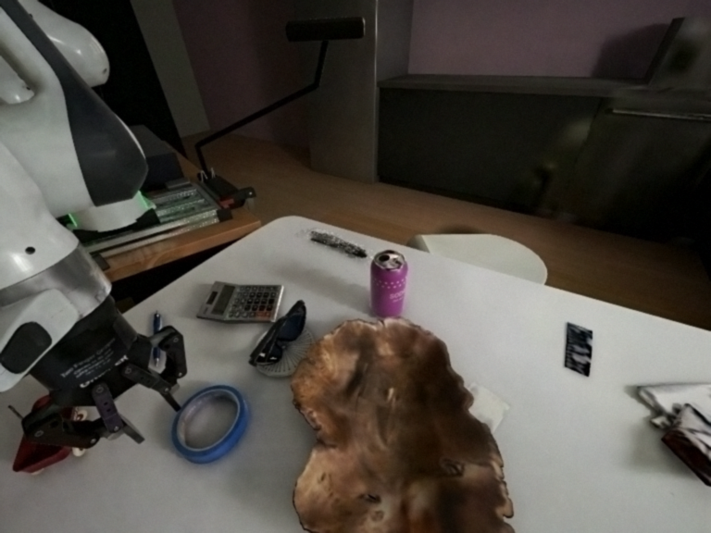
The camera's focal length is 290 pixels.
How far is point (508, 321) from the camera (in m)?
0.552
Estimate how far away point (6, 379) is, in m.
0.181
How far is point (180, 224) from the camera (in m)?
0.775
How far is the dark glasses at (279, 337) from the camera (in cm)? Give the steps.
Physical size ≈ 13.0 cm
Opposite edges: (258, 365), (305, 306)
Apparent size = √((305 − 258)² + (365 − 306)²) = 75 px
Depth = focal length × physical size / apparent size = 290 × 13.0 / 75 = 50.3 cm
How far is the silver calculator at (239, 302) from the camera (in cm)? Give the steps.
Physical size ≈ 14.2 cm
Opposite edges: (204, 301), (279, 305)
Apparent size = √((279 − 204)² + (305 − 301)²) = 75 px
Depth = focal length × physical size / apparent size = 290 × 14.2 / 75 = 54.9 cm
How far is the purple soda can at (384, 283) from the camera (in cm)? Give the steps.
Physical size ≈ 6.3 cm
Opposite edges: (370, 283), (406, 284)
Apparent size = √((406 − 370)² + (284 − 283)²) = 36 px
Depth = focal length × physical size / apparent size = 290 × 6.3 / 36 = 50.8 cm
